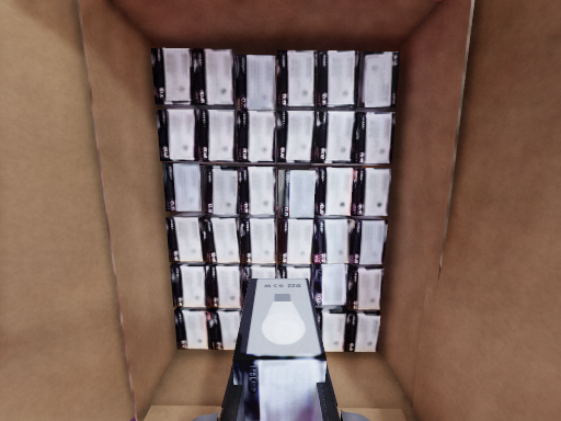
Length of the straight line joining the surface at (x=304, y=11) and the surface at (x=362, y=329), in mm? About 314 millimeters, straight-line.
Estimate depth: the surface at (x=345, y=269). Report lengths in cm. Depth: 25.2 centimeters.
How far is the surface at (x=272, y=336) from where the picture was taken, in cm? 10.4 centimeters or so.
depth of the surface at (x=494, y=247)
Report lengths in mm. I'd estimate 137 millimeters.
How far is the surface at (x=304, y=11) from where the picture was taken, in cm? Around 18.3 centimeters.
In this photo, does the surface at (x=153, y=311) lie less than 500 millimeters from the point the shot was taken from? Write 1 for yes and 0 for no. 1
